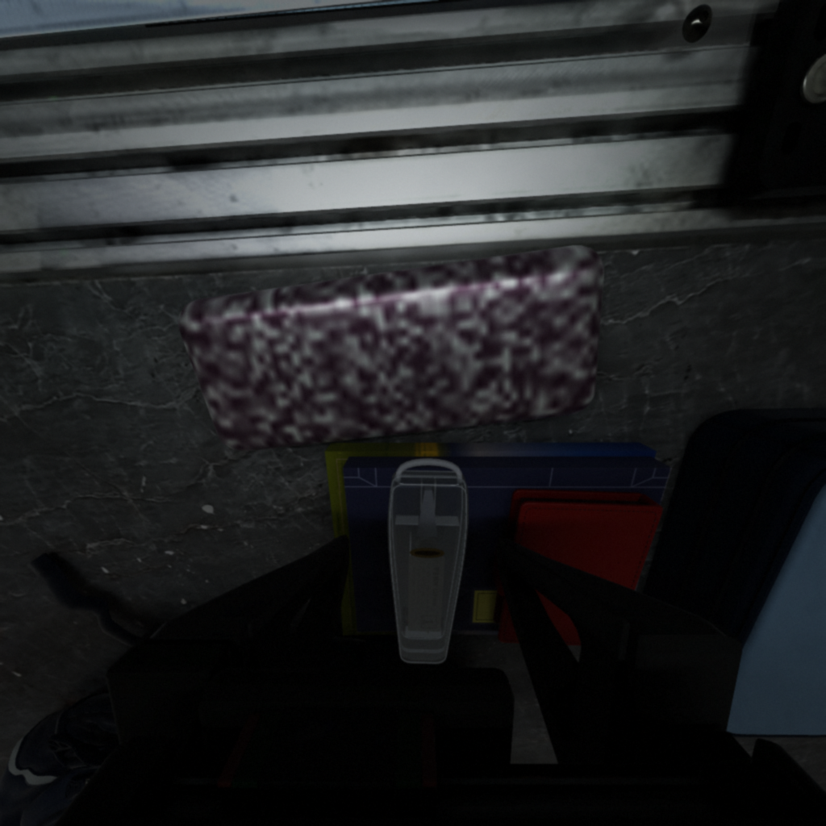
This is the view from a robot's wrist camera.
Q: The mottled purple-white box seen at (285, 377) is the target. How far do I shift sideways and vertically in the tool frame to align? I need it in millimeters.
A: 65 left and 83 up
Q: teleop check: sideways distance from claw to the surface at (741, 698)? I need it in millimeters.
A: 185 right
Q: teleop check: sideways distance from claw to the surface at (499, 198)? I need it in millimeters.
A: 39 right
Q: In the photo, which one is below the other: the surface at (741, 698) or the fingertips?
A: the surface at (741, 698)
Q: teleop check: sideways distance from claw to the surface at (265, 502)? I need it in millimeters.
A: 109 left
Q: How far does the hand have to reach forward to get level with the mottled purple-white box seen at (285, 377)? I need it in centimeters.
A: 1.0
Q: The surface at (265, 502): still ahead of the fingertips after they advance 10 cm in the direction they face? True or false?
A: false
